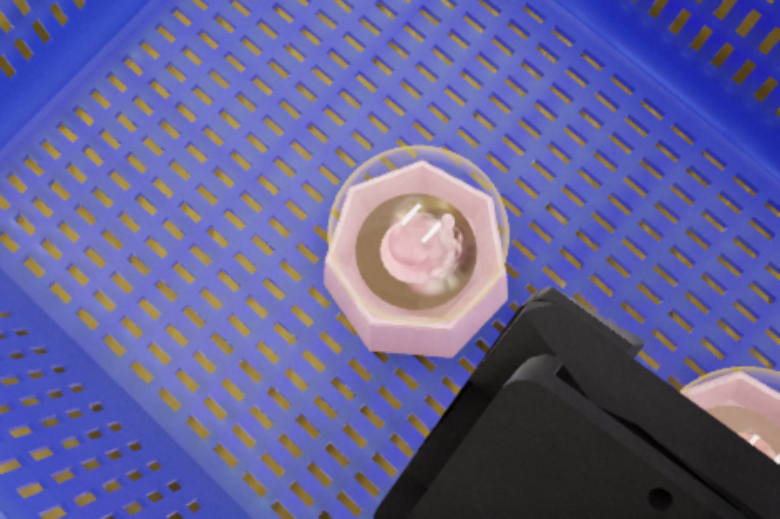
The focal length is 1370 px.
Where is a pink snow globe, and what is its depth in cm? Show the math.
Position in the image: (417, 284)
Edges: (328, 242), (505, 257)
Apparent span = sqrt((505 - 328)^2 + (257 - 242)^2) = 178 px
Actual span: about 4.2 cm
Depth = focal length * actual span / apparent span = 1370 * 4.2 / 178 = 32.3 cm
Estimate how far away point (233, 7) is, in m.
0.402
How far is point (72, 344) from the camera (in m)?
0.375
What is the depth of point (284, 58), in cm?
39.6
